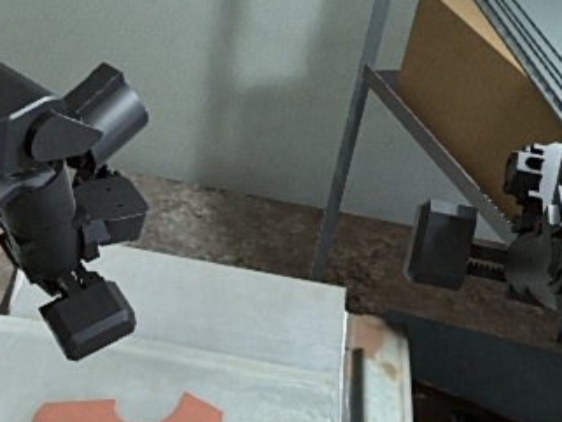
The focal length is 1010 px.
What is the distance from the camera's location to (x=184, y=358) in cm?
102.6

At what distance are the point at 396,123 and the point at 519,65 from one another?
90.1 centimetres

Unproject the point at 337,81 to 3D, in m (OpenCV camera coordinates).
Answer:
(0.105, -0.249, 1.987)

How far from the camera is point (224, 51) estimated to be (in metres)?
1.971

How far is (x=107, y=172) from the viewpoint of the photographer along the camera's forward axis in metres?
0.826

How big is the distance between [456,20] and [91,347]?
0.659 m

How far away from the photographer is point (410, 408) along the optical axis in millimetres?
1084

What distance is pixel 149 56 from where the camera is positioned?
199.0cm

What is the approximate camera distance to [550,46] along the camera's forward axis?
112.5 cm

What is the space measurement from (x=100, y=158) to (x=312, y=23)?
122.7 cm

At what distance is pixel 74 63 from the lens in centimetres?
201.2

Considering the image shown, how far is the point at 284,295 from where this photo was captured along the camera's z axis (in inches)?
44.52

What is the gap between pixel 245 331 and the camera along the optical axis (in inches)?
42.42

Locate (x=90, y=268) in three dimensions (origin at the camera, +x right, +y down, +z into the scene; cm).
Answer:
(-21.2, 6.4, 110.9)

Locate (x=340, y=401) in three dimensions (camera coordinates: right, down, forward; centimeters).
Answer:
(6.0, 19.7, 106.1)
